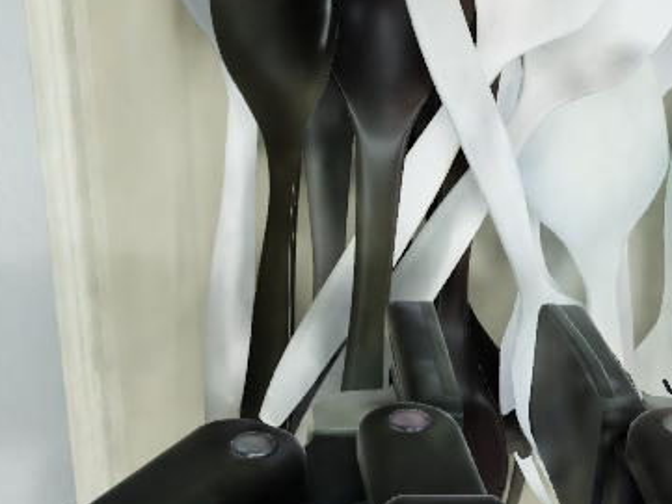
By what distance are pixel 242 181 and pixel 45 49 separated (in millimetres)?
64

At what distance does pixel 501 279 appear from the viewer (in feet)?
0.847

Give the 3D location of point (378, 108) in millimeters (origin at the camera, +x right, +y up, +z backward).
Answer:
(9, 29, -226)

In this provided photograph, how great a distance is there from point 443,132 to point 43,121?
0.081m

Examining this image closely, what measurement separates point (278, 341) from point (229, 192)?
36 mm

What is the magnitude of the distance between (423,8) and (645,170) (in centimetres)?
6.1

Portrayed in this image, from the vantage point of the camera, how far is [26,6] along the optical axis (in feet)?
0.610

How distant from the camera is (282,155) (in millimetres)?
234

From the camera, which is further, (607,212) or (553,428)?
(607,212)

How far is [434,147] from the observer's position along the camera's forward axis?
0.228 metres

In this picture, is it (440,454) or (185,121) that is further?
(185,121)

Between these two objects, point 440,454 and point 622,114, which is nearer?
point 440,454

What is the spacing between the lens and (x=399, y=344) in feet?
0.506

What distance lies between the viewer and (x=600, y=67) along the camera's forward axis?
8.83 inches

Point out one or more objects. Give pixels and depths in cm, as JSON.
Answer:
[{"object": "white plastic utensil", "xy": [432, 19], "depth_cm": 21.2}, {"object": "cutlery", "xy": [300, 25], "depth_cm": 21.1}]

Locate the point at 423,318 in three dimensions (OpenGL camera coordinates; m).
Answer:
(0.013, -0.010, -0.162)

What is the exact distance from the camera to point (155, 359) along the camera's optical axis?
231mm

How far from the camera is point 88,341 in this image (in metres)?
0.203
